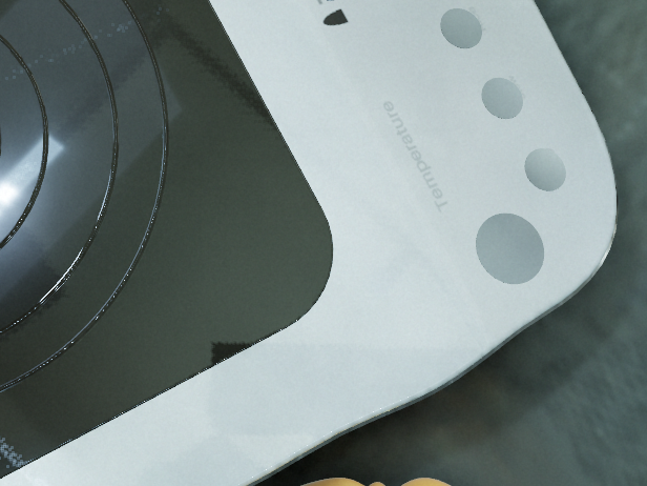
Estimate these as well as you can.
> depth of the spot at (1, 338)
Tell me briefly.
Somewhere near 5.1 in.
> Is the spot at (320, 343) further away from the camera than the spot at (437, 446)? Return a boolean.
False
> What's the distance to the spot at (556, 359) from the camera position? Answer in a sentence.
It's about 6.3 in away.
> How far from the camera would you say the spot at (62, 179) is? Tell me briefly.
Estimated at 5.2 in.
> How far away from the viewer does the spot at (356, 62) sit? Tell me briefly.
Estimated at 5.4 in.
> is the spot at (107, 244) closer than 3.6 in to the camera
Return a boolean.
False
